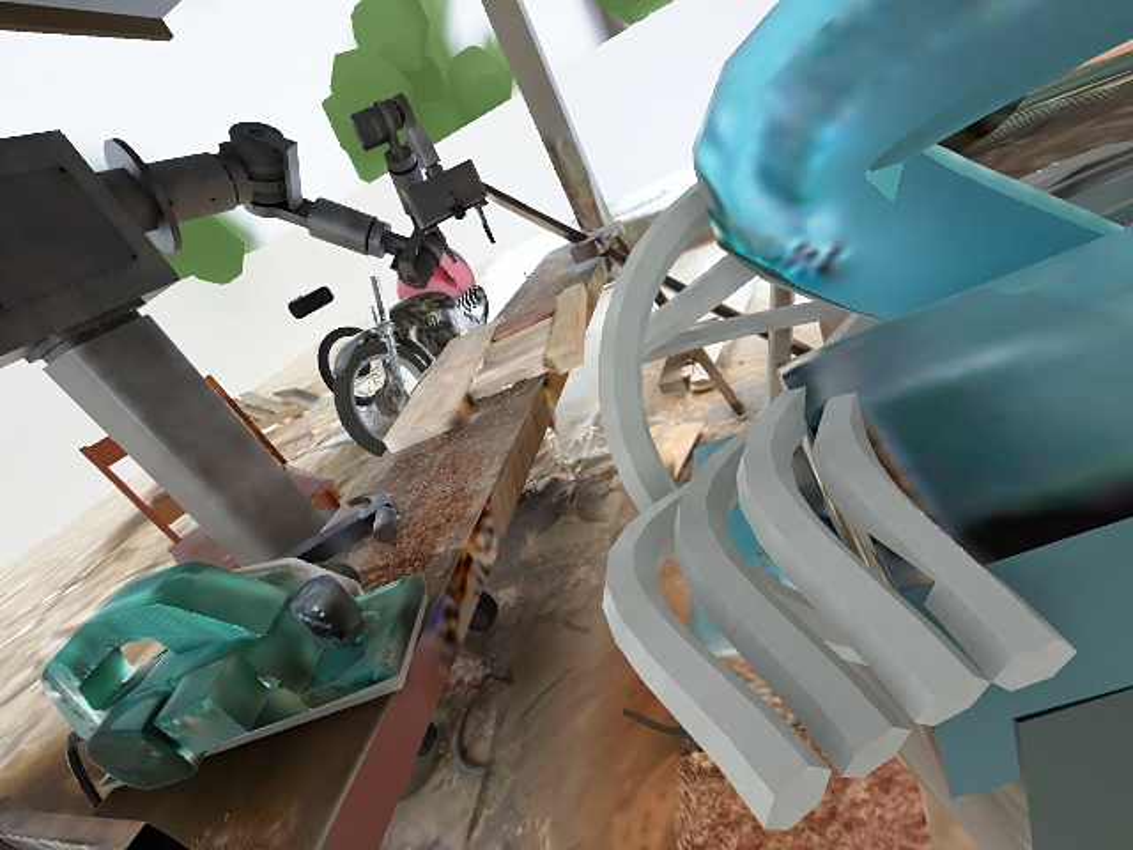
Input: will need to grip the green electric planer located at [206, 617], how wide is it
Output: 151 mm
